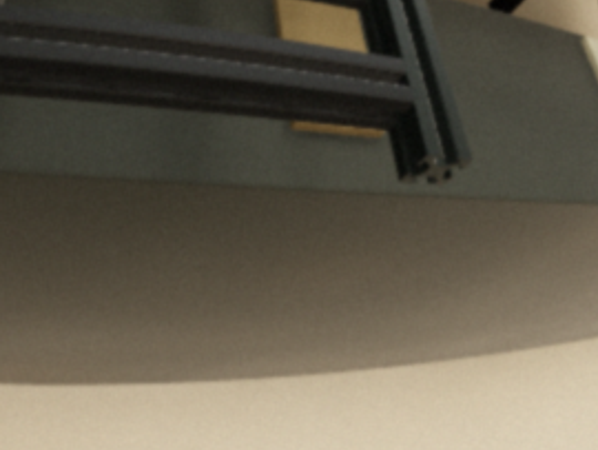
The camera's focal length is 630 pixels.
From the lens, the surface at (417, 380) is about forty-two inches away.
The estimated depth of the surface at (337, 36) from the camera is sixteen inches.
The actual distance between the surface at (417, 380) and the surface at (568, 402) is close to fourteen inches.
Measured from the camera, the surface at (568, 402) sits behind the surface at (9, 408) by fourteen inches.
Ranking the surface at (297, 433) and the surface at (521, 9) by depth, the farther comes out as the surface at (521, 9).
